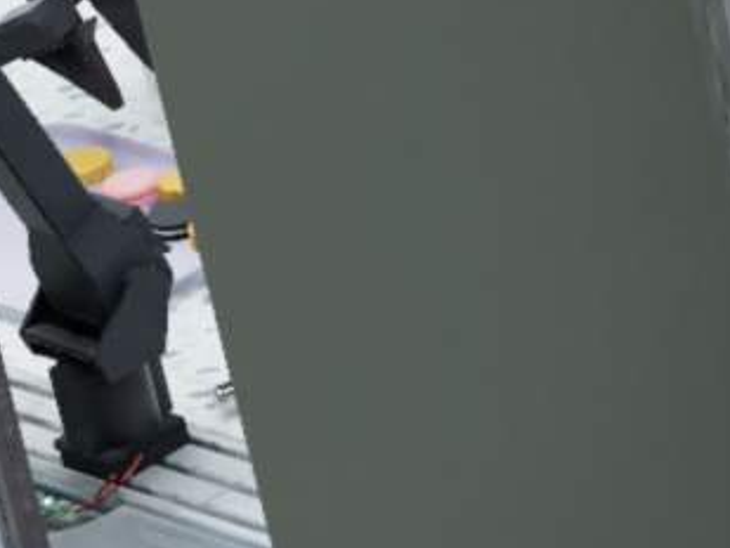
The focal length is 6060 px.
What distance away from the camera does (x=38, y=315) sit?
386.6 centimetres

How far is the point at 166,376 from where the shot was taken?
13.075 ft

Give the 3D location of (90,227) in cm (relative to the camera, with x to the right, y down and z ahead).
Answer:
(-17.2, -2.9, 380.3)

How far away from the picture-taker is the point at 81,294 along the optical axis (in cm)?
382.0

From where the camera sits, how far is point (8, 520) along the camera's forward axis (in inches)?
135.73

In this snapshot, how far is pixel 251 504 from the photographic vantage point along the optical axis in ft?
12.426

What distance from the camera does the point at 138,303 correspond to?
12.519 feet

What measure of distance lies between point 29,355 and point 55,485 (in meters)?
0.191

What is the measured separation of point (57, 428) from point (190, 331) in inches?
5.24

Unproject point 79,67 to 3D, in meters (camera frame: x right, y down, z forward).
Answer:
(-0.202, -0.146, 4.271)

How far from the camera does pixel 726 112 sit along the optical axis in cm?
342.4

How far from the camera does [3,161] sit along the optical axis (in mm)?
3754

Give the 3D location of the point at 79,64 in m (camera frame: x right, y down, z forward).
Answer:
(-0.202, -0.147, 4.270)

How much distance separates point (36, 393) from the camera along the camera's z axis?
158.05 inches

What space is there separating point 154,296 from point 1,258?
0.397 meters

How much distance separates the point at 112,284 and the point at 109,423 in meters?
0.097
